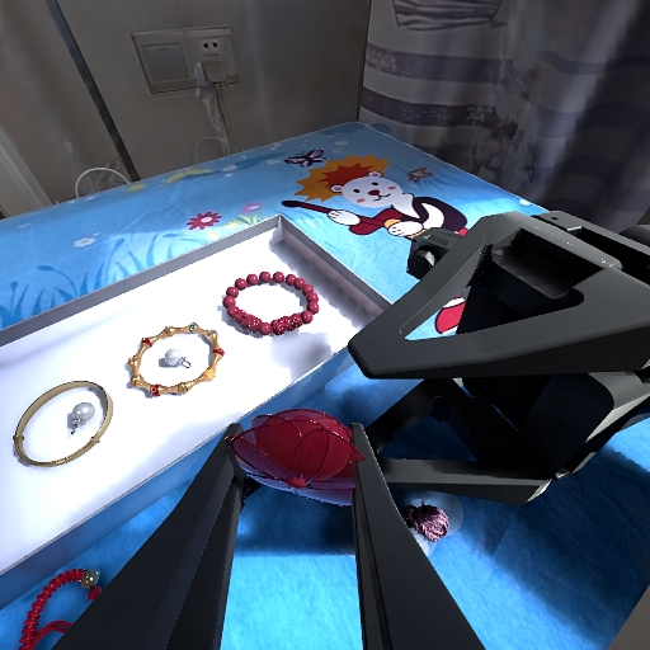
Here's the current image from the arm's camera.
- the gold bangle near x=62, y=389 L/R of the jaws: left
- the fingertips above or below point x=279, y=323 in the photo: below
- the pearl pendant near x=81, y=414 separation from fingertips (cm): 20.2
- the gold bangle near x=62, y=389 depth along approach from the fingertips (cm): 9.6
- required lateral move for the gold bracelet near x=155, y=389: left
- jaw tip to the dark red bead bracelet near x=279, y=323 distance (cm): 17.9
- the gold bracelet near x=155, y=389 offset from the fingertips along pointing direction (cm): 9.2
